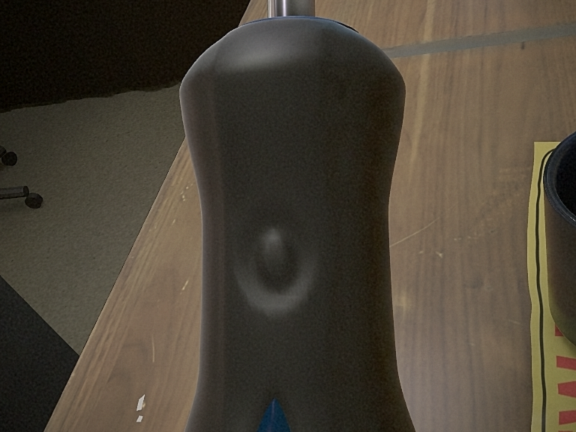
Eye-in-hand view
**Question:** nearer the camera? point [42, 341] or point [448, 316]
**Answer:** point [448, 316]

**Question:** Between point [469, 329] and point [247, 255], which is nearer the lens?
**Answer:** point [247, 255]

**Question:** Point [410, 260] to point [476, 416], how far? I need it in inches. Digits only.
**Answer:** 4

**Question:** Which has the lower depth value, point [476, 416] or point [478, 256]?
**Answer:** point [476, 416]

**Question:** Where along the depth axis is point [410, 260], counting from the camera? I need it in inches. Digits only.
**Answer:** 15

